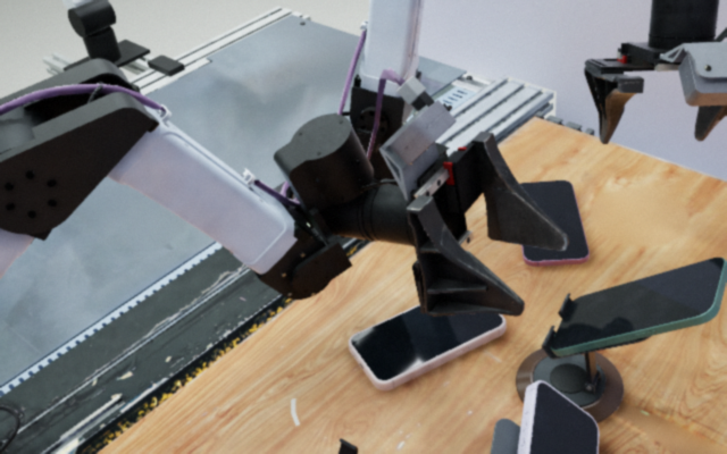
What's the distance to the spot at (390, 59) from the camera position? (Unit: inches)
Answer:
33.7 in.
Can you tell me which is farther away, the black phone seen at (611, 317) or the spot at (123, 251)?
Answer:
The spot at (123, 251).
Depth of the pink edged phone seen at (410, 336) from the viewer? (Unit: inches)
Answer:
31.0 in.
Camera-to-spot at (117, 43) range? (Unit: inches)
Answer:
54.3 in.
Say the depth of the spot at (201, 246). (Unit: inches)
Answer:
37.6 in.
Is it the spot at (212, 252) or the spot at (140, 81) that's closer to the camera?
Answer:
The spot at (212, 252).
What distance separates the spot at (325, 100) from the camera? (Unit: inches)
Answer:
47.1 in.
